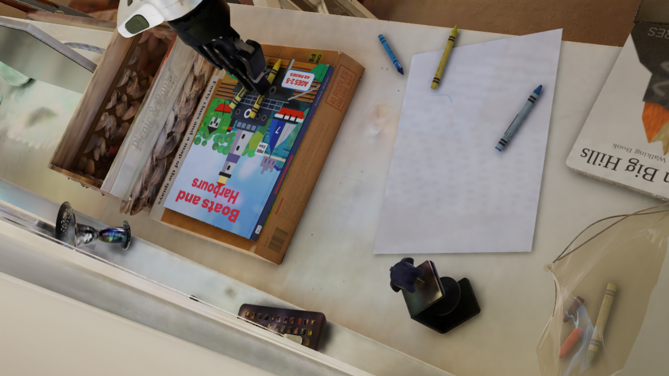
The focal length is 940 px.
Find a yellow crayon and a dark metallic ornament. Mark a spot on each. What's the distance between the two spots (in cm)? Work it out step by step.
Yellow crayon: at (454, 30), depth: about 121.1 cm
Dark metallic ornament: at (115, 233), depth: about 133.6 cm
Gap across the image: about 53.8 cm
Depth gap = 133.6 - 121.1 = 12.5 cm
Total distance = sqrt(gap across the image^2 + depth gap^2) = sqrt(53.8^2 + 12.5^2) = 55.2 cm
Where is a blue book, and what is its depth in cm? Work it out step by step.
Position in the image: (221, 191)
Edge pixels: (209, 224), (285, 58)
Size in pixels = sqrt((285 - 209)^2 + (224 - 58)^2) = 183 px
True size: about 25.5 cm
Distance from the camera = focal length * true size / size in pixels = 940 * 25.5 / 183 = 131.0 cm
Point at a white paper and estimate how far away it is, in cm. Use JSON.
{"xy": [432, 187], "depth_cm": 114.0}
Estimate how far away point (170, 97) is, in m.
1.395
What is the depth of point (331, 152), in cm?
127.5
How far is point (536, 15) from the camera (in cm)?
258.0
